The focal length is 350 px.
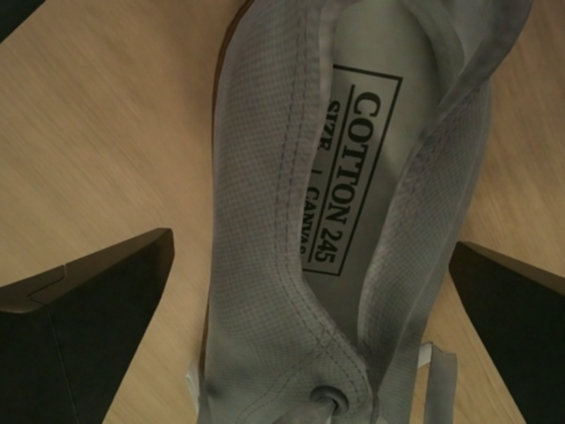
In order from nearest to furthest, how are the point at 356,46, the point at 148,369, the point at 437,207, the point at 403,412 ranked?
1. the point at 437,207
2. the point at 356,46
3. the point at 403,412
4. the point at 148,369

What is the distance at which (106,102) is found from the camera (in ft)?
0.390

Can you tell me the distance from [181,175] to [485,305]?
0.105 meters

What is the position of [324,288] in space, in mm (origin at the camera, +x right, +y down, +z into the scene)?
(15, 28, 128)

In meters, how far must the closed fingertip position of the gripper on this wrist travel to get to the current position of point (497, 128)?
0.076

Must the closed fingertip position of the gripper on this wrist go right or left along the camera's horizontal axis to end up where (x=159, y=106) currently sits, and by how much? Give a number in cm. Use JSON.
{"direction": "left", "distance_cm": 5.1}

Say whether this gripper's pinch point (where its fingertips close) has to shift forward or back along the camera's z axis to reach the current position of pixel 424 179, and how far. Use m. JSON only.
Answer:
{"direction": "back", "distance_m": 0.050}

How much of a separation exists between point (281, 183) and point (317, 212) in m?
0.053

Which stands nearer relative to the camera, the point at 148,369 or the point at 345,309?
the point at 345,309

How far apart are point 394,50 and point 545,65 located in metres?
0.059

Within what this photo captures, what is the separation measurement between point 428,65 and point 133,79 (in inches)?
3.57

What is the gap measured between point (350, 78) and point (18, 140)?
118mm

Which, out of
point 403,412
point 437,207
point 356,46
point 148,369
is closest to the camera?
point 437,207

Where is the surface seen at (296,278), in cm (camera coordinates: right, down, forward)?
(0.3, 1.4, 7.2)

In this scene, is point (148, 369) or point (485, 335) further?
point (148, 369)

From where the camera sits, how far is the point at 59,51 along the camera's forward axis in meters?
0.113

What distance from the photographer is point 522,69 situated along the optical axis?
0.111 m

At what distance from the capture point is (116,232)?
0.459 feet

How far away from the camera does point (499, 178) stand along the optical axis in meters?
0.126

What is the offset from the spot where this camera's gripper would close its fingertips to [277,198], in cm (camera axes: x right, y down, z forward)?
(-1.0, -1.5, -4.7)

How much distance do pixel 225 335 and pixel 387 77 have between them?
79 mm

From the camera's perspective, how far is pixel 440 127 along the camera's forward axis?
0.049m

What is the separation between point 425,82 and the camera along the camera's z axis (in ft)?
0.298

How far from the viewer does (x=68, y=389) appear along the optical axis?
0.064 metres

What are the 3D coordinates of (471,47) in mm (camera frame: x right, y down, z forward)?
(24, -21, 44)

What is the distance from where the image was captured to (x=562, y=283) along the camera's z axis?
0.077 m
